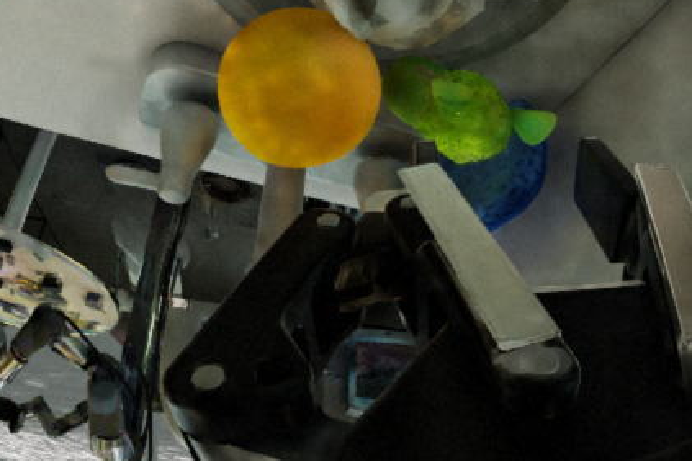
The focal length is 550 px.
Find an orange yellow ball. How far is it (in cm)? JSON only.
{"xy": [308, 77], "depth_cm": 18.2}
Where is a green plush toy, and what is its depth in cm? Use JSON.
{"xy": [470, 133], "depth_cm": 20.7}
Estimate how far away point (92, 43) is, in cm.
22.6
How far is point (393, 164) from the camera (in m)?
0.273
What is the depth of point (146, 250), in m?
1.741
